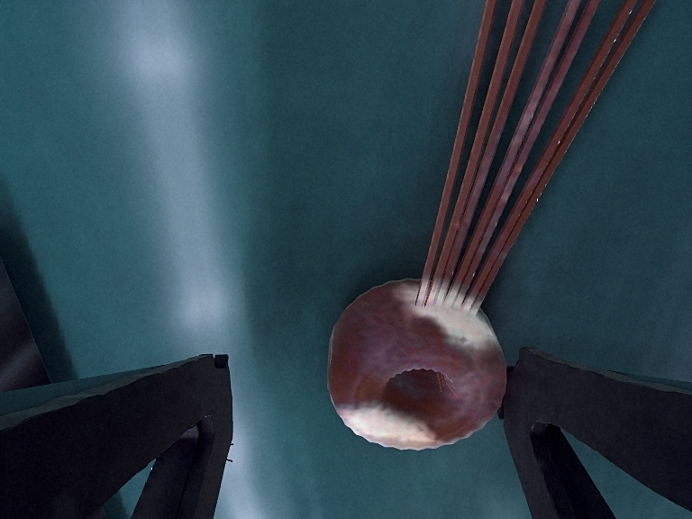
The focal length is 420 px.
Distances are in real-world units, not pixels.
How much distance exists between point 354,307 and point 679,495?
0.050 metres

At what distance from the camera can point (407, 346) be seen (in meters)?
0.067

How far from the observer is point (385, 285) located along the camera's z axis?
0.254 feet

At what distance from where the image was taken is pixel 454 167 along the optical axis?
6.0 cm

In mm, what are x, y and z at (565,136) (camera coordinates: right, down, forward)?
(31, -17, 59)

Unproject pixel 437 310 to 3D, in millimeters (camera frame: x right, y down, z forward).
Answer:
(15, 8, 68)

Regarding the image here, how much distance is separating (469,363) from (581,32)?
49 millimetres

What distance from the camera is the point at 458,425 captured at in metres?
0.076

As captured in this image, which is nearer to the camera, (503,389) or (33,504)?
(33,504)

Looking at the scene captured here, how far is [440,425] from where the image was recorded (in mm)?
76

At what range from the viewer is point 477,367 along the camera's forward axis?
0.223 ft

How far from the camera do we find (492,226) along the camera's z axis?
64mm

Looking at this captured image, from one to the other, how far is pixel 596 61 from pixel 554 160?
0.013m

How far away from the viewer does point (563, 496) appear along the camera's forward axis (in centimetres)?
5.9

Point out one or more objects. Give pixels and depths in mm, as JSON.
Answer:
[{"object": "copper coil", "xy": [422, 332], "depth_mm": 66}]

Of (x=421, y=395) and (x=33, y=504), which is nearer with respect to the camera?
(x=33, y=504)

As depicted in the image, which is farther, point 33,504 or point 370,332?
point 370,332

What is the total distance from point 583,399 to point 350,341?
3.5 cm
